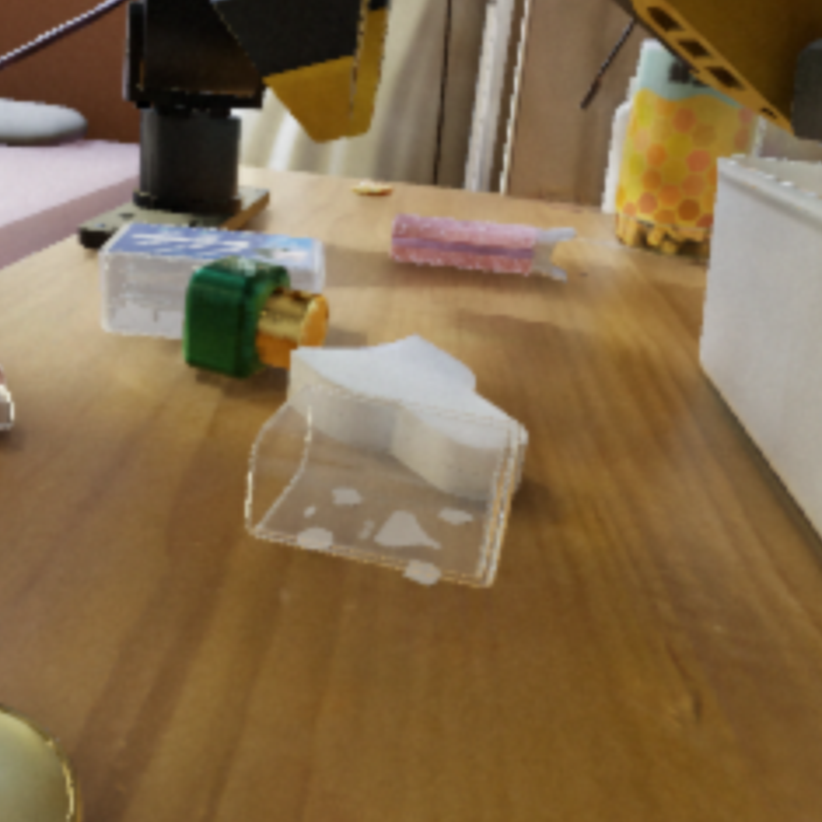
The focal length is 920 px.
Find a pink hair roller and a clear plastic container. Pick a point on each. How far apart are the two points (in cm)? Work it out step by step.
Pink hair roller: pixel (519, 253), depth ≈ 53.3 cm
Clear plastic container: pixel (355, 501), depth ≈ 21.6 cm
Gap across the image ≈ 12.5 cm
Depth gap = 53.3 − 21.6 = 31.7 cm
Total distance = √(gap across the image² + depth gap²) = √(12.5² + 31.7²) = 34.1 cm
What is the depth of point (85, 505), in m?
0.242
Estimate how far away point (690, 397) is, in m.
0.367
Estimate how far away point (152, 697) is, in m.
0.175
